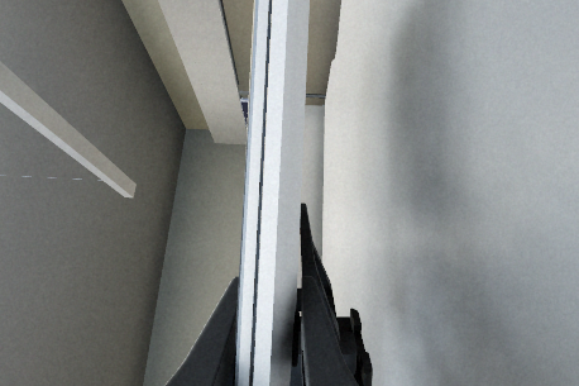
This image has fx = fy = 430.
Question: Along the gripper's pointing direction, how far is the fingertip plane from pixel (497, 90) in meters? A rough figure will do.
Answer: 0.08 m or so.

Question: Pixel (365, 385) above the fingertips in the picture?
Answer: No.

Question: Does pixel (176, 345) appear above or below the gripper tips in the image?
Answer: Pixel (176, 345) appears below the gripper tips in the image.

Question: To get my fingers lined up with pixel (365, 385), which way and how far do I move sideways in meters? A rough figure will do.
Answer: Just about 0.05 m to the right.

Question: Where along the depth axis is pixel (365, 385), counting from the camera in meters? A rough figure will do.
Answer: 0.24 m or so.

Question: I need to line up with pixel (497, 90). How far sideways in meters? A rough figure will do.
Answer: Maybe 0.09 m to the right.

